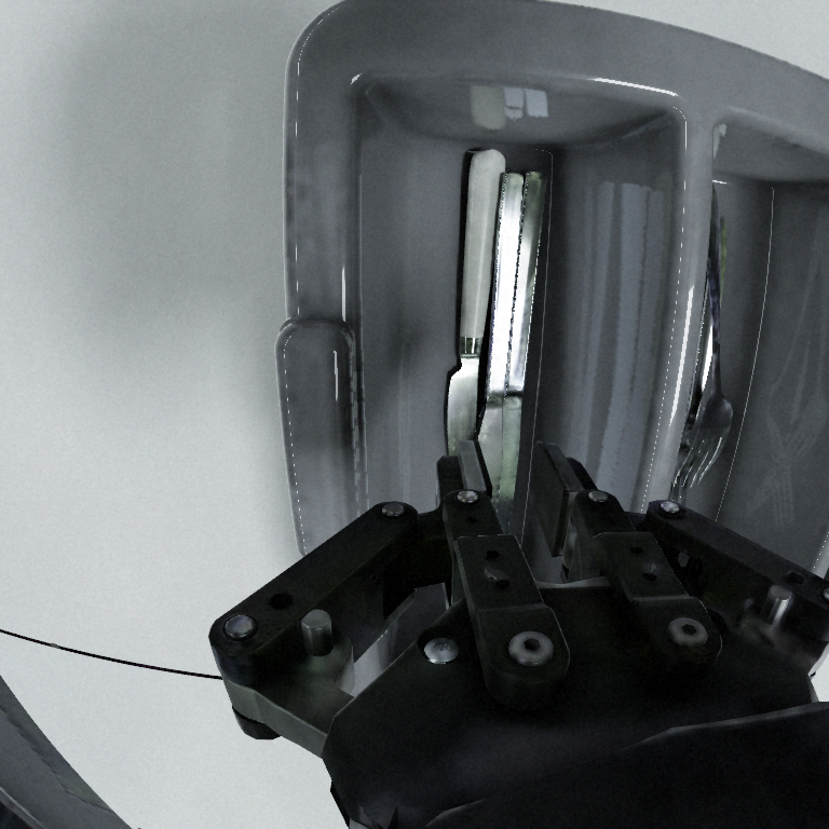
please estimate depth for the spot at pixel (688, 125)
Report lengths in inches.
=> 5.5
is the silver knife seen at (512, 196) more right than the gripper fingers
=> Yes
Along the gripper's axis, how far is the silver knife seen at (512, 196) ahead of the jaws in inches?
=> 3.5
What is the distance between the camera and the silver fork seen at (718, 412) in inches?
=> 9.8
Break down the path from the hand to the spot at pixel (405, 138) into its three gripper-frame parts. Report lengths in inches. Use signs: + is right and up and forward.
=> -1.3, 4.8, 3.2
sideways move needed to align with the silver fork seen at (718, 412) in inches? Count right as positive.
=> 5.3
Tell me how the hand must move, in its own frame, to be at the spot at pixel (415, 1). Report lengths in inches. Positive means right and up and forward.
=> -1.1, 6.2, 0.4
